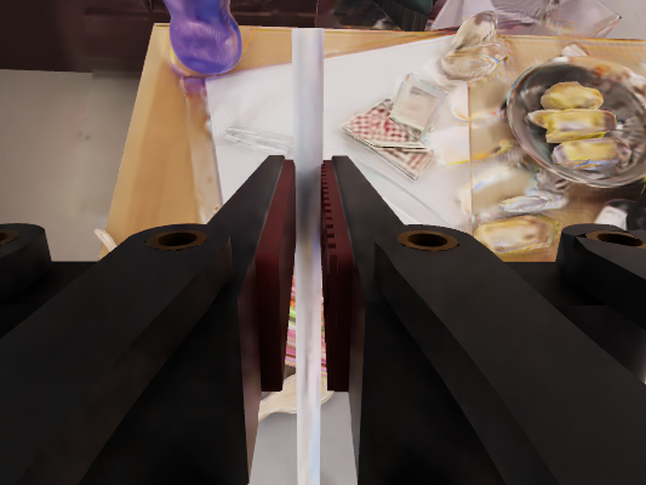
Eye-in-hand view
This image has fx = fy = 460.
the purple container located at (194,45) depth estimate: 43.0 centimetres.
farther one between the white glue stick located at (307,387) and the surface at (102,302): The white glue stick located at (307,387).
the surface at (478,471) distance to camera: 5.1 centimetres.
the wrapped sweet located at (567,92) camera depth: 44.2 centimetres.
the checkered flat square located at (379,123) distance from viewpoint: 43.4 centimetres.
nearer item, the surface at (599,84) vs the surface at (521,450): The surface at (521,450).
